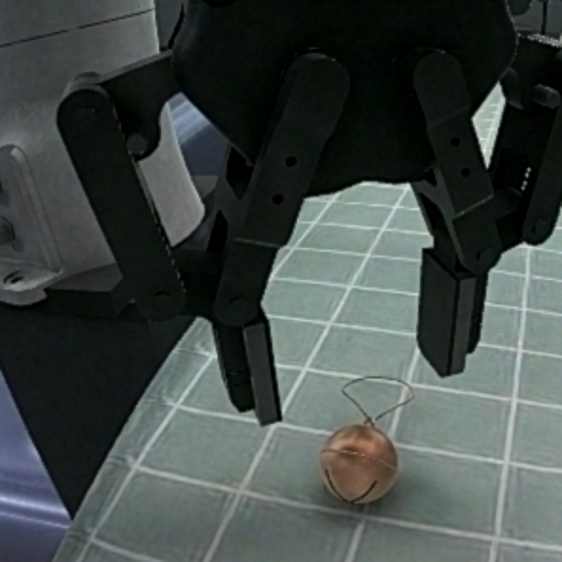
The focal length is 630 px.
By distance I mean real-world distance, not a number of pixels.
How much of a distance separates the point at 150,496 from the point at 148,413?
4.8cm

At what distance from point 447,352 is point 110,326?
23.8 centimetres

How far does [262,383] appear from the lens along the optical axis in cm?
17.1

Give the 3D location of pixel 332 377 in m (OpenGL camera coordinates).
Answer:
(0.022, -0.042, -0.273)

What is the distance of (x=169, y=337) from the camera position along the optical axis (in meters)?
0.383

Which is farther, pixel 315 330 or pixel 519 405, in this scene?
pixel 315 330

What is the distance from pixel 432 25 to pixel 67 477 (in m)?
0.446

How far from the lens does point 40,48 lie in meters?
0.312

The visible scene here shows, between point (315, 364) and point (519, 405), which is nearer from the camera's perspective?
point (519, 405)

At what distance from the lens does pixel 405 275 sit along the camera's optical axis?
34.6 cm

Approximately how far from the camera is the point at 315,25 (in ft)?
0.425

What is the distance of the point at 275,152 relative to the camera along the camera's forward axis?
13.5cm

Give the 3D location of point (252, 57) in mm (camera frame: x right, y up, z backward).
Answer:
(-7, 48, -130)

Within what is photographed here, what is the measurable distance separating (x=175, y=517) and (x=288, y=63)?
15.8cm

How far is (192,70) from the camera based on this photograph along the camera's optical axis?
128 mm

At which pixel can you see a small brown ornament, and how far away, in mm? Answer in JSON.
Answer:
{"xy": [347, 470], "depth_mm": 195}

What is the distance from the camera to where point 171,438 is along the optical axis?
0.816ft

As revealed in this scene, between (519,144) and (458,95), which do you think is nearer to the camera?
(458,95)
